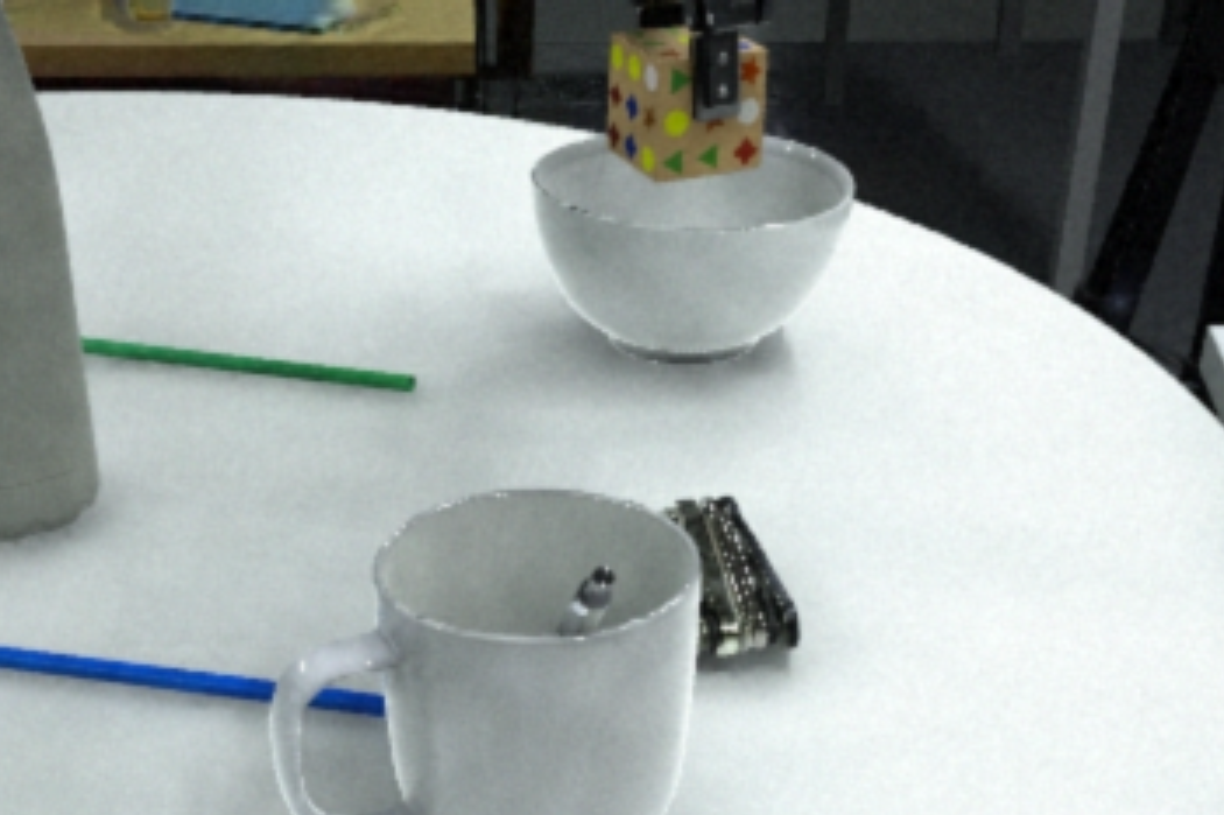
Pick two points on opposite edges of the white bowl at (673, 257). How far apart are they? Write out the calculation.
True span ≈ 13.7 cm
Opposite edges: (542, 250), (839, 250)
Span in the image = 839 − 542 = 297 px
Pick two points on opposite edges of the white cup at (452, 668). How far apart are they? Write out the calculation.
True span ≈ 10.5 cm
Opposite edges: (322, 643), (688, 716)
Span in the image = √((688 − 322)² + (716 − 643)²) = 373 px
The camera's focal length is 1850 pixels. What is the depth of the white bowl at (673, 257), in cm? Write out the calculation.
Depth = focal length × true span / span in the image = 1850 × 13.7 / 297 = 85.3 cm
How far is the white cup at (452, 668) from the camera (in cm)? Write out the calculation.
Depth = focal length × true span / span in the image = 1850 × 10.5 / 373 = 52.1 cm
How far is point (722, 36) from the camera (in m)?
0.797
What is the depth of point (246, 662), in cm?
65.7
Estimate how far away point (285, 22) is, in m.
1.439
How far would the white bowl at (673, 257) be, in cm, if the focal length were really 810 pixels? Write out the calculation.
Depth = focal length × true span / span in the image = 810 × 13.7 / 297 = 37.4 cm
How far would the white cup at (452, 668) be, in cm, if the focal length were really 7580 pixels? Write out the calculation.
Depth = focal length × true span / span in the image = 7580 × 10.5 / 373 = 213.4 cm
